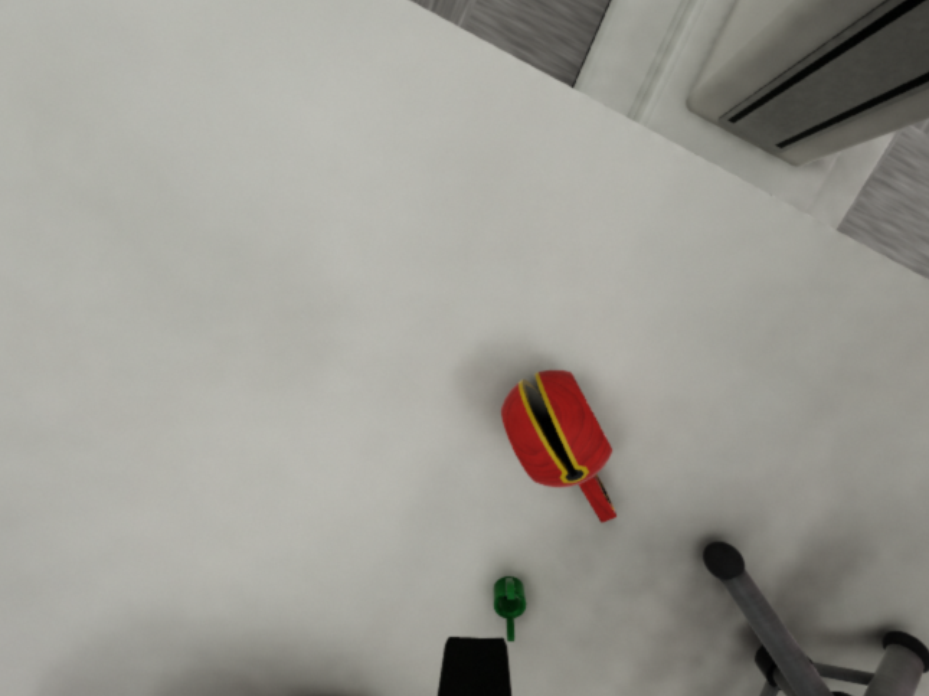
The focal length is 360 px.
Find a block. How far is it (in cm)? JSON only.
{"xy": [548, 440], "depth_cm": 13.7}
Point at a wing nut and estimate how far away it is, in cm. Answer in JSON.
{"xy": [504, 610], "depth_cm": 19.8}
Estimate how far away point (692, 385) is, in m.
0.181
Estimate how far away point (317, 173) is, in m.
0.161
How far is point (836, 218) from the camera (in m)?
0.571
